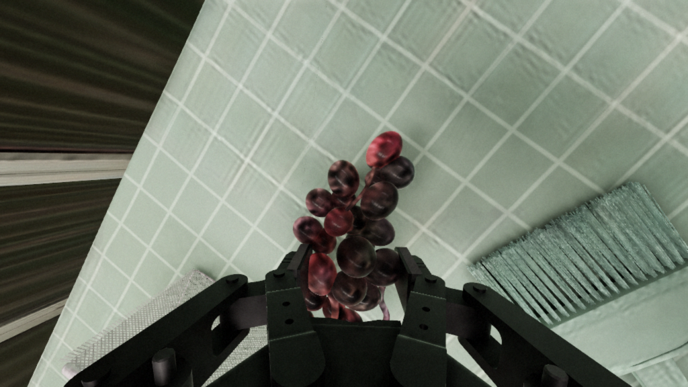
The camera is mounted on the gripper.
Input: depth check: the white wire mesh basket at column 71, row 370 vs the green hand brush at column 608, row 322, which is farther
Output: The green hand brush.
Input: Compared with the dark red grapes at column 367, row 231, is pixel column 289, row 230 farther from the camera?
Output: Yes.
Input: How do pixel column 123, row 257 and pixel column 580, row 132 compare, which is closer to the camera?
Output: Pixel column 580, row 132.
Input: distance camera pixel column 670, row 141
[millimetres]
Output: 164 millimetres.
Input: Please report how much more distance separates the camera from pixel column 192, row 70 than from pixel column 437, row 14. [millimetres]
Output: 43 millimetres.
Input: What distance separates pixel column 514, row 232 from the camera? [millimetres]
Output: 190 millimetres.
